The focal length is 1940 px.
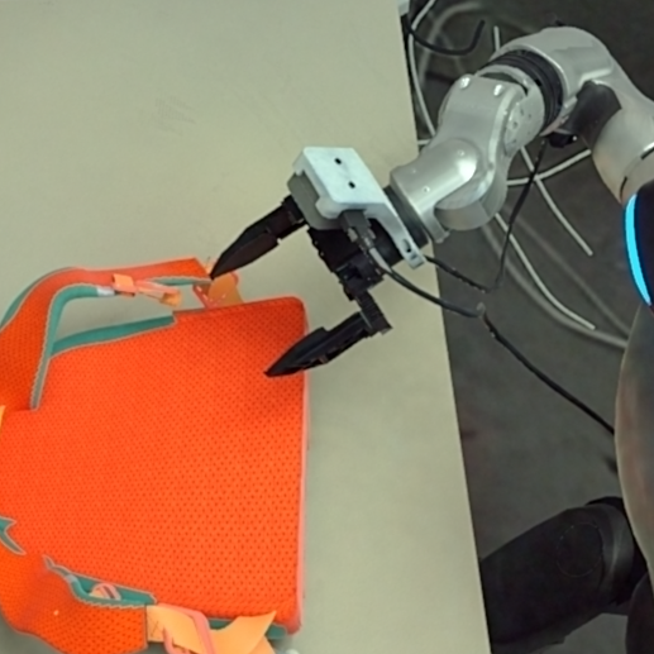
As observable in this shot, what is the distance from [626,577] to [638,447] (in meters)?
0.408

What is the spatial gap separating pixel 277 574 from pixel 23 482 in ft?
0.700

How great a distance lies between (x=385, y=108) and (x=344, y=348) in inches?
17.99

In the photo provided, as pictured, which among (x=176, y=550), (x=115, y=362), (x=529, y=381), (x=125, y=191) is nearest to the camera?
(x=176, y=550)

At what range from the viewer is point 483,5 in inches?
109.98

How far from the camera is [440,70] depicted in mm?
2727

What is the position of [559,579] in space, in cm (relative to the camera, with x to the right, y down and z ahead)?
(19.6, 21.4, 163.9)

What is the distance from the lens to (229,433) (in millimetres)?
1396

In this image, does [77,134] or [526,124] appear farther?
[77,134]

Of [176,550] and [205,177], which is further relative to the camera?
[205,177]

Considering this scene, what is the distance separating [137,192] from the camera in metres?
1.647

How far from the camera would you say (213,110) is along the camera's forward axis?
1.697 m

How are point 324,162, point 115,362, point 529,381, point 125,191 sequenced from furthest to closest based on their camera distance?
point 529,381, point 125,191, point 115,362, point 324,162

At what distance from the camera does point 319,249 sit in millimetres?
1288

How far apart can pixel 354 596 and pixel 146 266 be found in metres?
0.294

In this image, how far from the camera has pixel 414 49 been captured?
274.5 centimetres

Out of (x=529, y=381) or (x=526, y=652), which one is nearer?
(x=526, y=652)

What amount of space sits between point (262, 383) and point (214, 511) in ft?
0.344

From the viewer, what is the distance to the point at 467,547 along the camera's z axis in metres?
1.482

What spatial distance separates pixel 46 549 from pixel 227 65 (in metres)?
0.526

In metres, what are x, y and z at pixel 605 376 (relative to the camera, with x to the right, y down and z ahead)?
(0.354, 0.063, 2.471)

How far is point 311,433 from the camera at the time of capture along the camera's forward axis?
1.530 meters

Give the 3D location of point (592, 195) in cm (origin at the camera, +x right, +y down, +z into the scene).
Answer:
(35.9, -17.8, 262.1)
